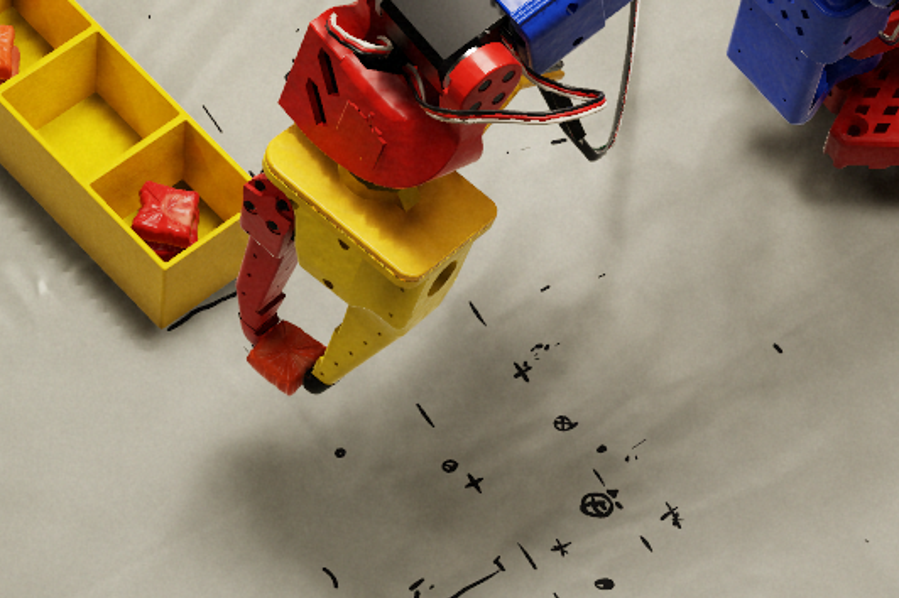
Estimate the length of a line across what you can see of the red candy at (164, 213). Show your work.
Real span ≈ 2.1 cm
Edge pixels: (158, 243), (171, 187)
Apparent span = sqrt((171 - 158)^2 + (243 - 187)^2) = 57 px
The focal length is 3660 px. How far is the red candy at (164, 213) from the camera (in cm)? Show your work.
Distance from the camera = focal length * real span / apparent span = 3660 * 2.1 / 57 = 134.8 cm
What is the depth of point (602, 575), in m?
1.264
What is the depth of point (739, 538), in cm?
127.8
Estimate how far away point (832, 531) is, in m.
1.283
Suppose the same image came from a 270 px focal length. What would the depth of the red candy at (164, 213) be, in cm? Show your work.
Distance from the camera = focal length * real span / apparent span = 270 * 2.1 / 57 = 9.9 cm
